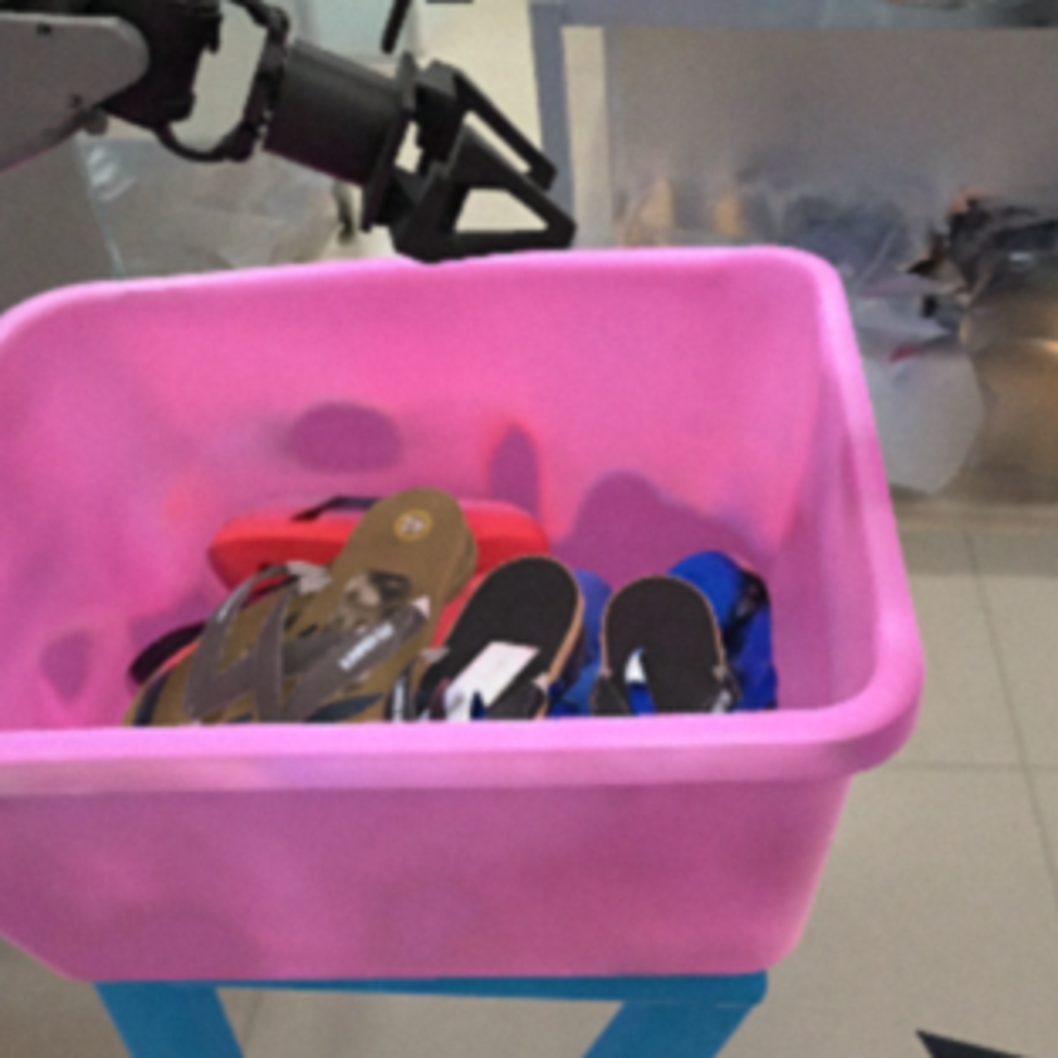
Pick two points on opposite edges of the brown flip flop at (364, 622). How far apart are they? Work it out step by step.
Actual size ≈ 9.8 cm
Edges: (287, 588), (425, 650)
Apparent size = √((425 − 287)² + (650 − 588)²) = 151 px
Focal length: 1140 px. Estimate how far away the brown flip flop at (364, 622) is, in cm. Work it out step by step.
Distance = focal length × actual size / apparent size = 1140 × 9.8 / 151 = 74.0 cm
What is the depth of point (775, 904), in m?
0.58
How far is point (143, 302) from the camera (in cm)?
75.5
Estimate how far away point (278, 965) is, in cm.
62.7
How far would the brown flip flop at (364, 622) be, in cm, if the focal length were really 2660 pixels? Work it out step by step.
Distance = focal length × actual size / apparent size = 2660 × 9.8 / 151 = 172.6 cm
